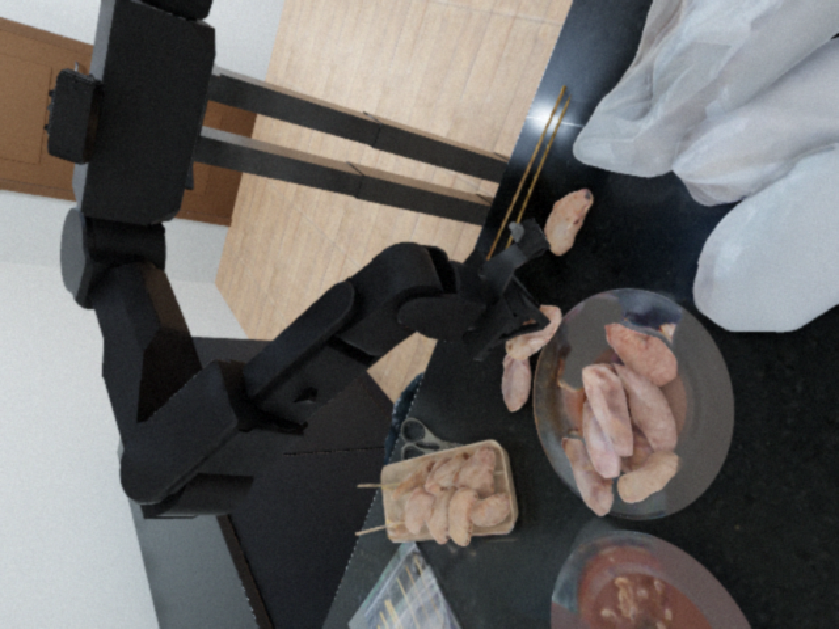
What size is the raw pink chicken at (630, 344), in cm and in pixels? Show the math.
True size ≈ 8.7 cm
Opposite edges: (604, 327), (676, 374)
Size in pixels = sqrt((676 - 604)^2 + (374 - 327)^2) = 86 px
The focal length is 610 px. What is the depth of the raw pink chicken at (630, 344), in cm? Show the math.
Depth = focal length * true size / size in pixels = 610 * 8.7 / 86 = 61.7 cm
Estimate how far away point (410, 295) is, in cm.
54.1
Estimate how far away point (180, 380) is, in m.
0.730
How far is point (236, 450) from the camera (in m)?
0.589
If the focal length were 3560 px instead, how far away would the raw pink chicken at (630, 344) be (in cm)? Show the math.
Depth = focal length * true size / size in pixels = 3560 * 8.7 / 86 = 360.1 cm
